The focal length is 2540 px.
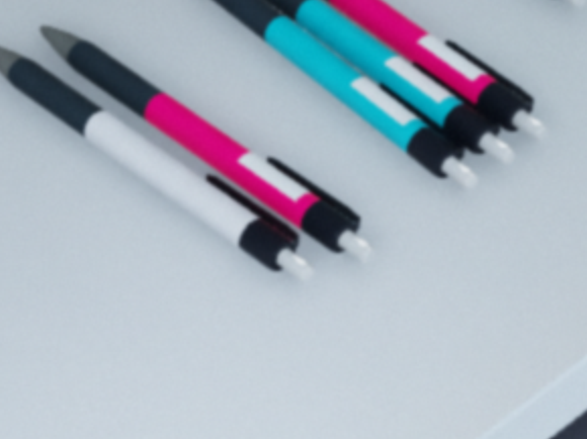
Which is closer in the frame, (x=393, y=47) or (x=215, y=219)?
(x=215, y=219)

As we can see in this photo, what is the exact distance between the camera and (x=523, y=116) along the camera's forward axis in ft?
2.37

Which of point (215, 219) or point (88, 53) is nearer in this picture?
point (215, 219)

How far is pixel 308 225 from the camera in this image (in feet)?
2.30

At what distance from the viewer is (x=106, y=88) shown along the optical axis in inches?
29.50

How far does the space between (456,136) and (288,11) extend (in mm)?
75

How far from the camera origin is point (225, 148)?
28.38 inches

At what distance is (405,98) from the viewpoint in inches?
28.92

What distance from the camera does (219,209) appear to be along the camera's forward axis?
0.70 metres

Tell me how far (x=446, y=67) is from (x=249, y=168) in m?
0.07

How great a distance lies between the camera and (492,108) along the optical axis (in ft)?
2.38

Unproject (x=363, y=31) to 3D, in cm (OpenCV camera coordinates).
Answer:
(2.1, -5.6, 75.3)

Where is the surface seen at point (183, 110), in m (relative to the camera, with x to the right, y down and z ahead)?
(-0.032, -0.032, 0.734)

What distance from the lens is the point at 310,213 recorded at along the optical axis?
70.1 cm

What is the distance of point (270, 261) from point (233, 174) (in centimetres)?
3.6

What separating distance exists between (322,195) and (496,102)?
0.06 meters
